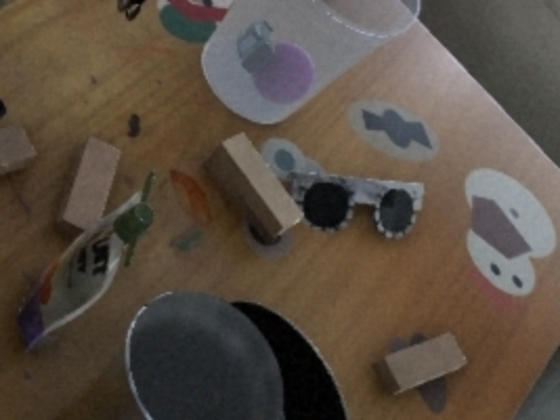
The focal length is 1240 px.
Estimate the camera's range to the sunglasses @ (395, 202).
A: 38.0 in
B: 60.3 in
C: 95.7 in
Answer: A
Distance of the grey cup @ (225, 400) from camera < 50 in?
A: Yes
B: No
Answer: A
I'd like the distance from the camera to the wooden block @ (439, 358).
A: 171.1 in
B: 16.5 in
C: 78.5 in
D: 36.0 in
Answer: D
